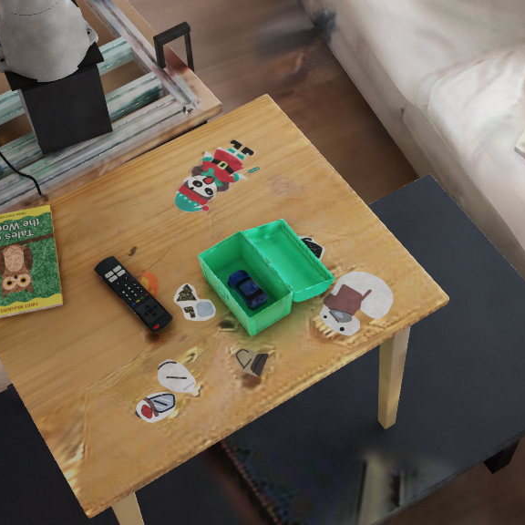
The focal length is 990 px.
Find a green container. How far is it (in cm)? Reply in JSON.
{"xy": [279, 248], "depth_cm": 151.3}
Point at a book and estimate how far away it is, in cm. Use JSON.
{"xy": [19, 252], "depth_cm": 152.9}
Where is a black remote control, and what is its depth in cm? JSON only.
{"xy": [109, 270], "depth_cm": 149.8}
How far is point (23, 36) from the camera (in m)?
1.670
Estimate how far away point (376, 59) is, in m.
2.731
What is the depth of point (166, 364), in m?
1.423
